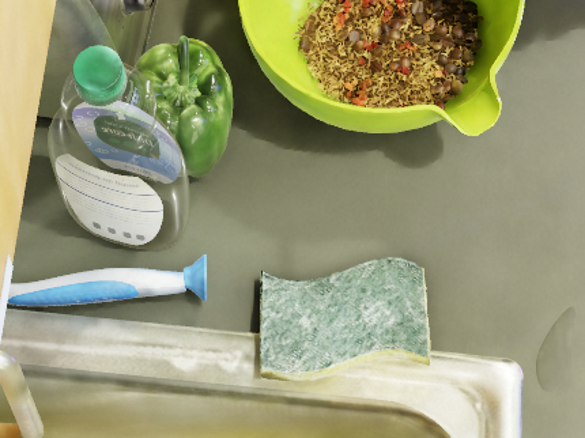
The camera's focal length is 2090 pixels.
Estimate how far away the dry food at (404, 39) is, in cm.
143.9
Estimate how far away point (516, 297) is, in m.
1.37
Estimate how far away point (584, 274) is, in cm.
137.9
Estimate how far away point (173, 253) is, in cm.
139.3
